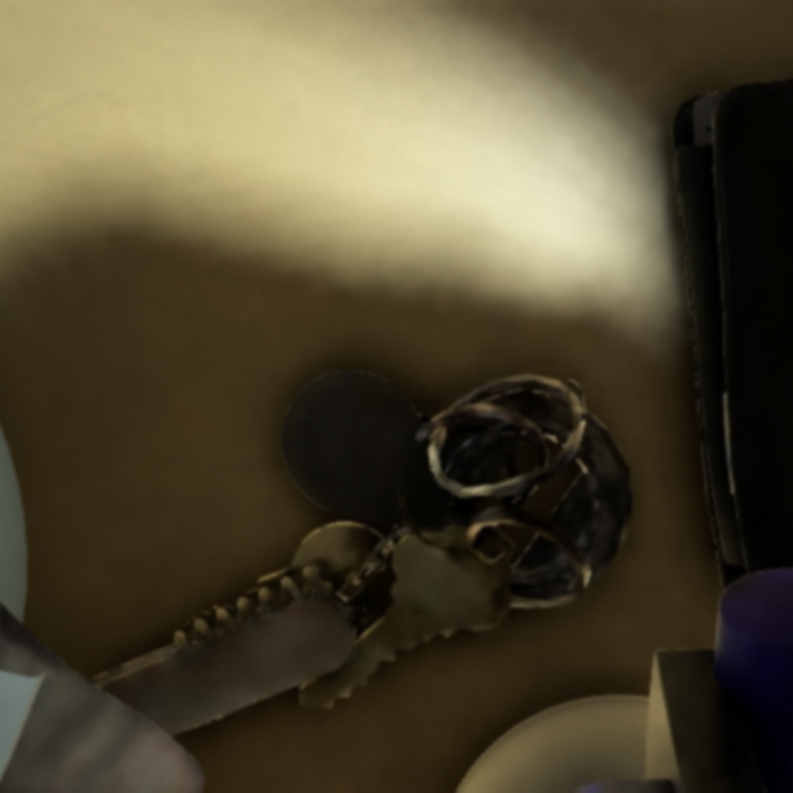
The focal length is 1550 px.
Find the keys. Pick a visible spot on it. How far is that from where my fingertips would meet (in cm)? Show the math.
Where the fingertips would meet: at (783, 733), depth ≈ 17.0 cm
Keys: at (439, 469), depth ≈ 30.4 cm
Ahead = object depth − fingertip depth = 30.4 − 17.0 = 13.4 cm
Right of the fingertips ≈ -4.9 cm
Down from the fingertips ≈ -2.3 cm
Total distance = √(ahead² + right² + down²) = √(13.4² + (-4.9)² + (-2.3)²) = 14.5 cm
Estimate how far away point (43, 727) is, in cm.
25.6
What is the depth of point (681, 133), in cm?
30.8
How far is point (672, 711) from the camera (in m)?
0.150
